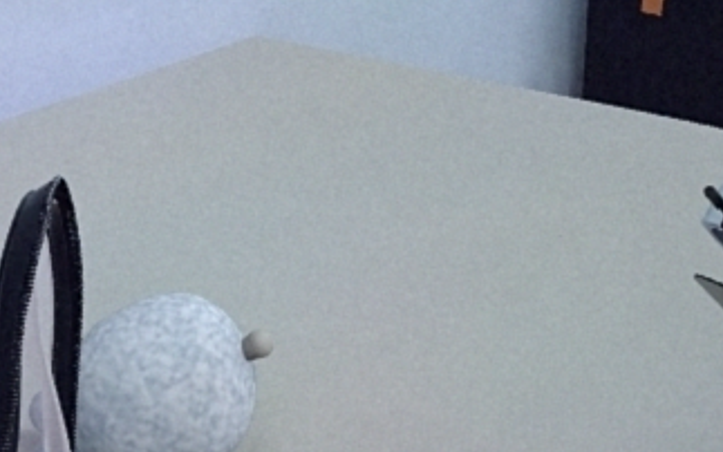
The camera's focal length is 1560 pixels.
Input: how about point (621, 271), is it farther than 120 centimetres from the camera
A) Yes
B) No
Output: B
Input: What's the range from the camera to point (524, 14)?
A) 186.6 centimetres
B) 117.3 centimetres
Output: A
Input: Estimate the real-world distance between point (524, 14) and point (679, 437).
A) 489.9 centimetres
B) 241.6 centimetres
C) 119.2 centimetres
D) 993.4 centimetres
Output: C
